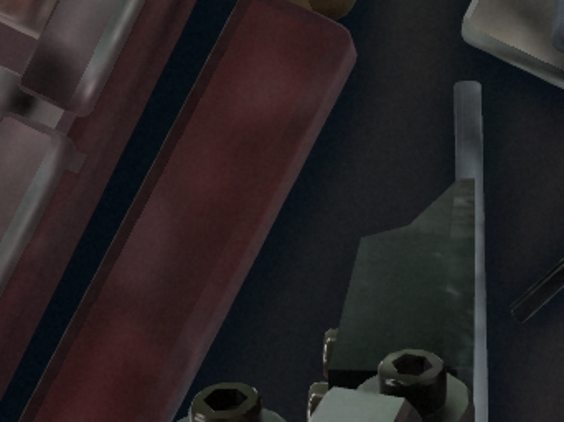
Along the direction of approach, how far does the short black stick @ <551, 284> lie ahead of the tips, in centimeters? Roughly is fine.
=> 8 cm
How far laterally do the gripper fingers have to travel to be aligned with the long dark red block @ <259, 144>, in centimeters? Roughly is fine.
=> left 6 cm
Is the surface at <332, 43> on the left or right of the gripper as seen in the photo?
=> left
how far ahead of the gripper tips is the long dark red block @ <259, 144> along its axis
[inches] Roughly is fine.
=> 3 in
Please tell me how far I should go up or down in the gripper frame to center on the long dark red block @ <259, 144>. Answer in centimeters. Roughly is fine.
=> down 2 cm
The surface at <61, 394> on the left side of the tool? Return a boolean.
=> true
